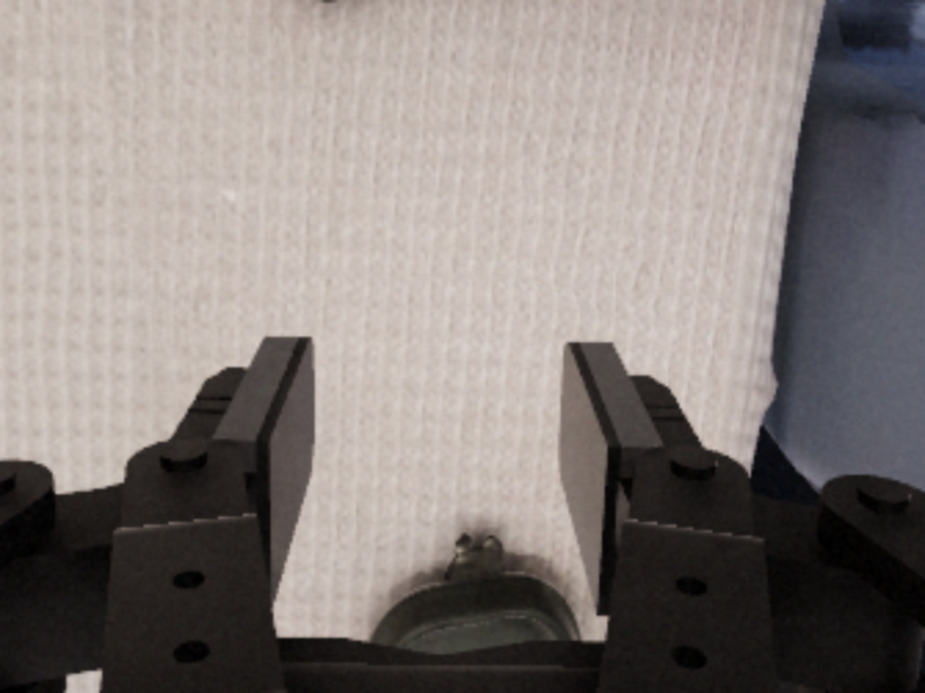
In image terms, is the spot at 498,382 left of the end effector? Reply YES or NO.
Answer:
NO.
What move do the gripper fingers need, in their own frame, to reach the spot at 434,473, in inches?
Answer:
Left by 0.1 inches / down by 5.4 inches / forward by 9.6 inches.
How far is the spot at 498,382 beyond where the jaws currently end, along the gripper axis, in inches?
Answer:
9.6 inches.
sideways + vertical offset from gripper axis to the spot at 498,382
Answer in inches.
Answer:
Right by 0.9 inches / down by 3.9 inches.
